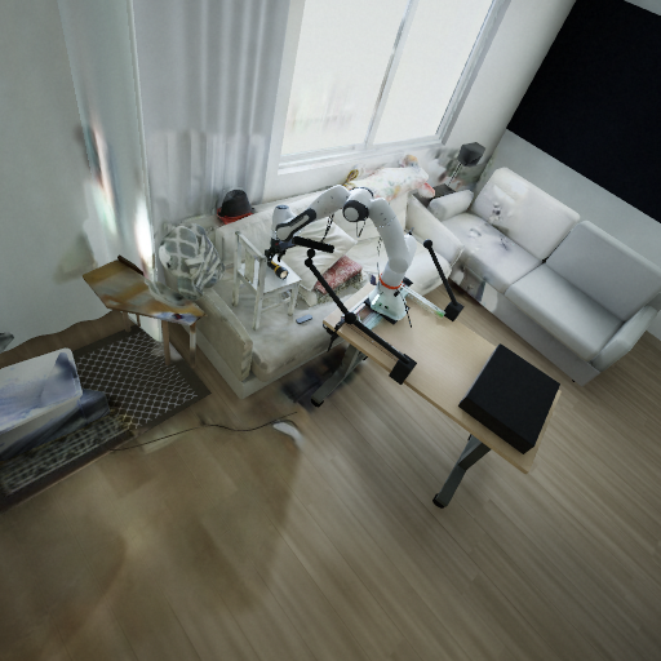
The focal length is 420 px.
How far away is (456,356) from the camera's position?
226.6cm

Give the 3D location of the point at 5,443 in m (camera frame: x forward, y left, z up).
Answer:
(2.022, 1.549, -0.539)

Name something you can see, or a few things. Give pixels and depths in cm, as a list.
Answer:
- black flat box (528,398): 207.4 cm
- red patterned textile (333,274): 284.6 cm
- white small chair (260,273): 221.6 cm
- black hat (239,205): 254.6 cm

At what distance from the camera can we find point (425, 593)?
2181 millimetres

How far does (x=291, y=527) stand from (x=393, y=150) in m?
2.892

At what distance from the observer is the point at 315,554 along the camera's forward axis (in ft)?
7.133

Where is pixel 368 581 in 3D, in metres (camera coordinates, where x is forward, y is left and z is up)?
(2.152, -0.193, -1.275)

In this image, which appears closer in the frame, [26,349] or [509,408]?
[509,408]

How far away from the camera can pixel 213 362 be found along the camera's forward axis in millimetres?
2650

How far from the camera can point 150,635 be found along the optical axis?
1814 millimetres

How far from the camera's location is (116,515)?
2072 mm

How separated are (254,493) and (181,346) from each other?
108.1 cm

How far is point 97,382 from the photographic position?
2.479 m

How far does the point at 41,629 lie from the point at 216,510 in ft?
2.638

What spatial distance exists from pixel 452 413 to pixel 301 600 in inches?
45.29

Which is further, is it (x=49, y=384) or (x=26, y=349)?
(x=26, y=349)

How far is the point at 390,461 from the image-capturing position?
8.571 feet

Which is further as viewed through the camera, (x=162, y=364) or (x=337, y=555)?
(x=162, y=364)
